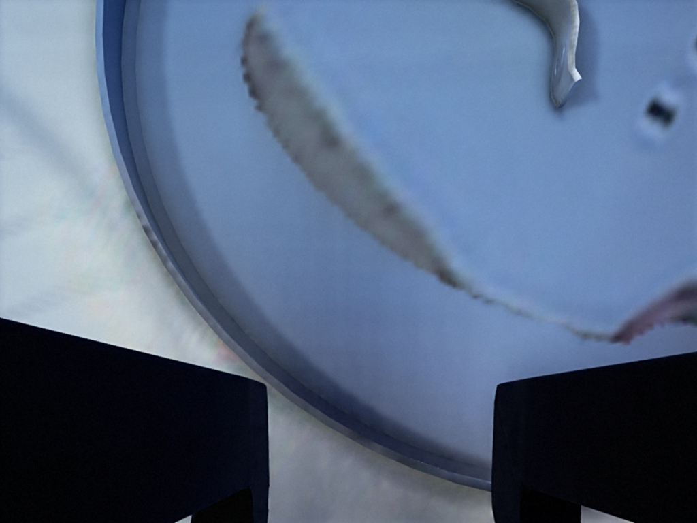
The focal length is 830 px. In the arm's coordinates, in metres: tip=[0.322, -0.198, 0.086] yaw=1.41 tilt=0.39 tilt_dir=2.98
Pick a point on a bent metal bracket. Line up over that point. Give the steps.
Bent metal bracket: pixel (554, 11)
Going straight down, the gripper lands at: (366, 437)
Offset right in the picture ≈ 0.041 m
Offset up in the picture ≈ 0.090 m
Picture right, in the arm's axes = (cos(yaw), sin(yaw)) = (cos(1.41), sin(1.41)) = (0.160, 0.987)
Picture up, in the arm's axes = (-sin(yaw), cos(yaw)) = (-0.987, 0.160)
Move = offset right * picture right + offset up * picture up = 0.041 * (0.160, 0.987) + 0.090 * (-0.987, 0.160) = (-0.082, 0.055) m
Goal = tip + move = (0.322, -0.198) + (-0.082, 0.055) = (0.240, -0.143) m
Length of the move = sqrt((-0.082)^2 + 0.055^2) = 0.099 m
Lined up already (within 0.02 m)? 0.099 >= 0.02, so no
